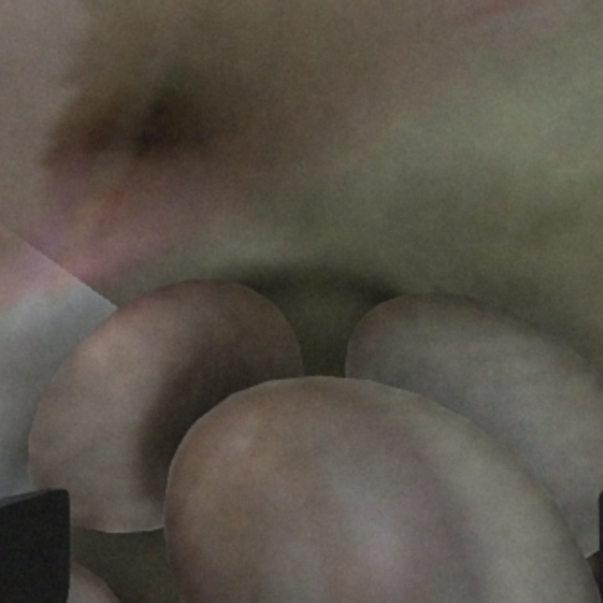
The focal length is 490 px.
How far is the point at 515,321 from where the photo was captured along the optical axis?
92mm

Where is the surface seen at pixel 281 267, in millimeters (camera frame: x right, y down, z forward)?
(-5, -10, 126)

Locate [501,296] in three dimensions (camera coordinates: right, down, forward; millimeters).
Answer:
(42, -2, 106)

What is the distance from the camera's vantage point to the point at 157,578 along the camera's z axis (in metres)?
0.12

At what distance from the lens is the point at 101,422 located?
81mm

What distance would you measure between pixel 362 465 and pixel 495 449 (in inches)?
0.73

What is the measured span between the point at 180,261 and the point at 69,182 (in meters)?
0.04

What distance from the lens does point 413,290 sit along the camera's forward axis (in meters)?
0.13

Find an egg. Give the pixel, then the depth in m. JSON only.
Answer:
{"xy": [382, 562], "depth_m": 0.051}

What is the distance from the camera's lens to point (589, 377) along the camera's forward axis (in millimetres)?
87

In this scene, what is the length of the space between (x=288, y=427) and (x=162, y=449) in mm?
31

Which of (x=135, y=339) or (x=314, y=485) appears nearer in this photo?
(x=314, y=485)

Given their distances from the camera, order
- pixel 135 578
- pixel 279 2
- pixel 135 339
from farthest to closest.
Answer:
1. pixel 135 578
2. pixel 135 339
3. pixel 279 2

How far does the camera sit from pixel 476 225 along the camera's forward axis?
8.7 cm

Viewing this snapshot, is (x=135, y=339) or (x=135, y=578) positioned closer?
(x=135, y=339)

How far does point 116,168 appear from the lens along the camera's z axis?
0.07 metres

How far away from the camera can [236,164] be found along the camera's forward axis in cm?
7.8
